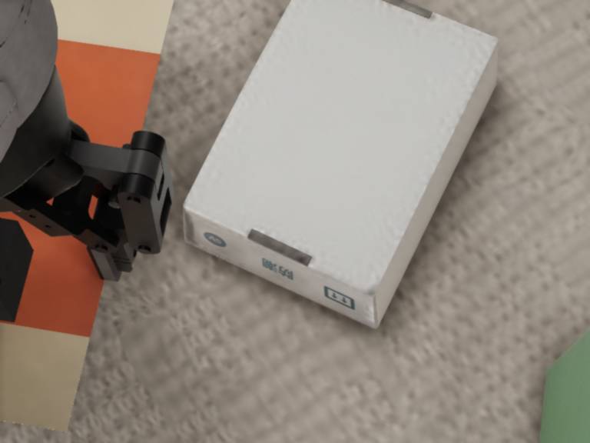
- distance from camera to the white cardboard box at pixel column 326, row 221: 756 millimeters.
- the surface at column 120, row 36 distance from viewpoint: 776 millimeters.
- farther item, the surface at column 24, row 46 vs the surface at column 487, row 95: The surface at column 487, row 95.
